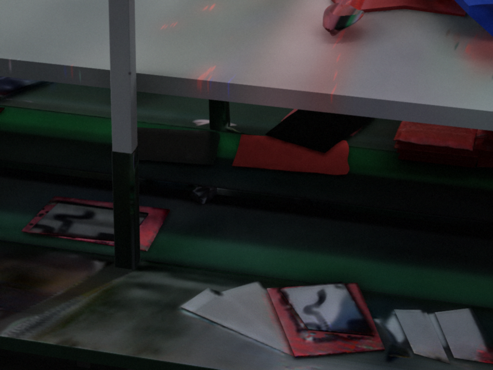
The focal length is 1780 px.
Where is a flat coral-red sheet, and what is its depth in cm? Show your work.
Location: (291, 158)
Opposite edges: (236, 151), (347, 158)
Apparent span = sqrt((347 - 236)^2 + (158 - 151)^2) = 111 px
True span: about 28.0 cm
Depth = focal length * true span / apparent span = 1780 * 28.0 / 111 = 449.0 cm
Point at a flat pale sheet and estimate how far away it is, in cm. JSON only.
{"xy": [256, 311], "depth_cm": 384.1}
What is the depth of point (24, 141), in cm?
455.6
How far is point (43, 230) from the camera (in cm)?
415.2
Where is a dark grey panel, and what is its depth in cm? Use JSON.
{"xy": [163, 143], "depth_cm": 451.7}
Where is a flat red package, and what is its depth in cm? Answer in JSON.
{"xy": [320, 346], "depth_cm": 371.2}
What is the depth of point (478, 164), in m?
4.396
